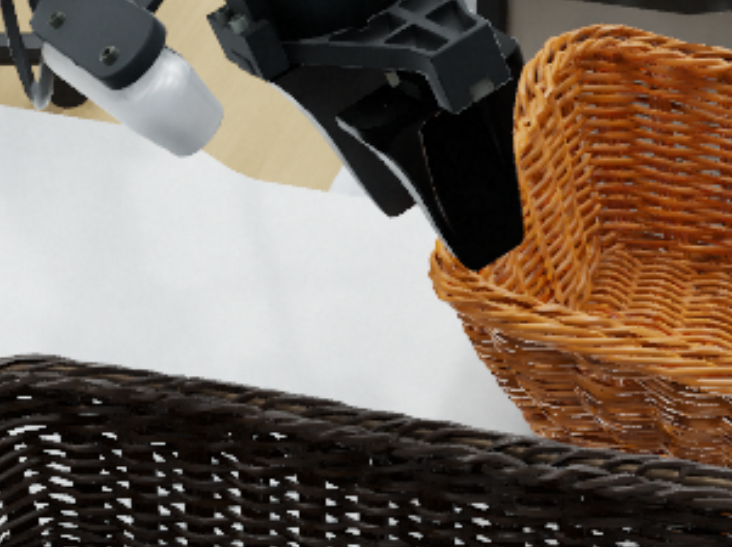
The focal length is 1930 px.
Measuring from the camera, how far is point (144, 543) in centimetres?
62.5

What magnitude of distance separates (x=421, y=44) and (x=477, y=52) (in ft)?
0.068

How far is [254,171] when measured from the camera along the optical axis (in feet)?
7.144

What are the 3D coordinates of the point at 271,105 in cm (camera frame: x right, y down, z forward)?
(-11.2, -19.8, 228.5)

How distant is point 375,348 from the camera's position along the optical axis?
30.30 inches

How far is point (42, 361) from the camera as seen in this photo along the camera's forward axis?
61.3cm

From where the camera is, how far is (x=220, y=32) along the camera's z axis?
0.589 metres

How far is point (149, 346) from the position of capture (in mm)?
772

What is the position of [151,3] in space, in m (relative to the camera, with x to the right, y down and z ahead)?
(-0.059, -0.075, 0.534)

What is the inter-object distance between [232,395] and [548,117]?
0.711 ft

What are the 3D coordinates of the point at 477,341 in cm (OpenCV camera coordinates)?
(3.9, 2.4, 67.5)

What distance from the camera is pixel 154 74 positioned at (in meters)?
0.519

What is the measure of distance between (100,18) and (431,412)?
0.250 m

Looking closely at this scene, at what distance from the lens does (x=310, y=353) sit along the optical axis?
0.768m

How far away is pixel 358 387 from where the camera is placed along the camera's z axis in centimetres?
75.1
